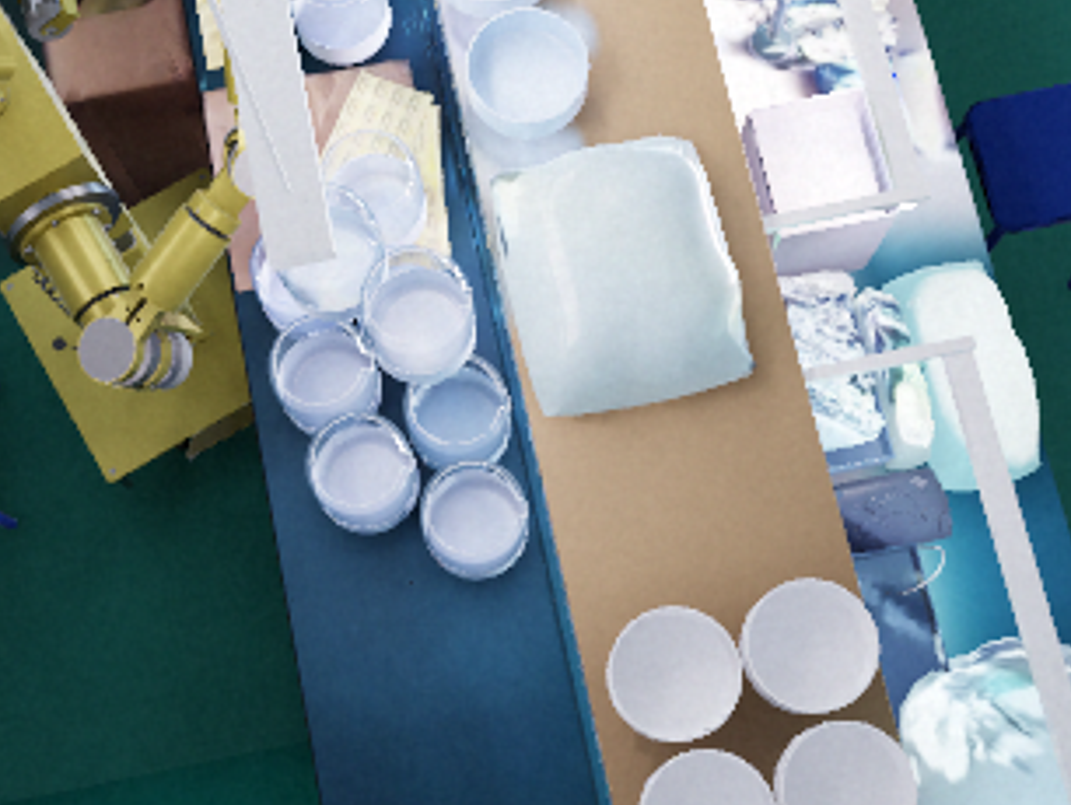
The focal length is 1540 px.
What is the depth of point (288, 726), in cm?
327.2
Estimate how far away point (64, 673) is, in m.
3.315
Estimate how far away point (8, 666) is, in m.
3.322
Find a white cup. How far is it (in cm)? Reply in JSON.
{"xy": [530, 92], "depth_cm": 230.5}
